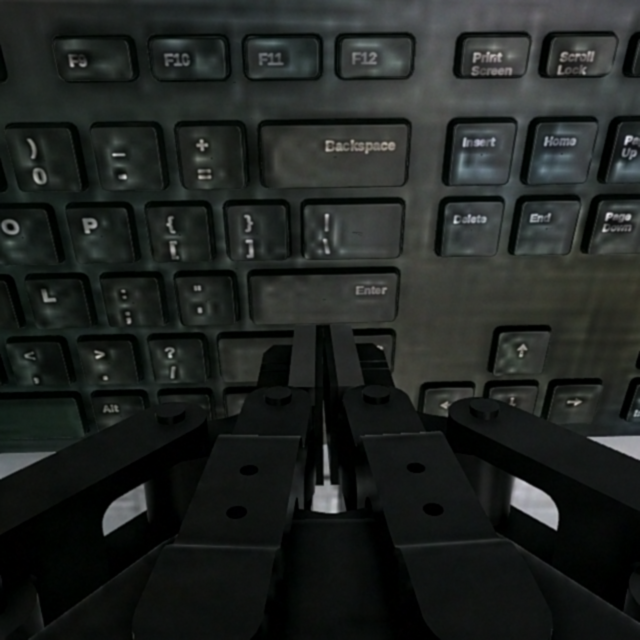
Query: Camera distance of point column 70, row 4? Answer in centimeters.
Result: 13.4 cm
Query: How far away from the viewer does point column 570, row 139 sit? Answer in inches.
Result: 5.9 in
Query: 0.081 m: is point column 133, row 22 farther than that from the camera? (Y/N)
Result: Y
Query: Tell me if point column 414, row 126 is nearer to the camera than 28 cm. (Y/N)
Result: Y
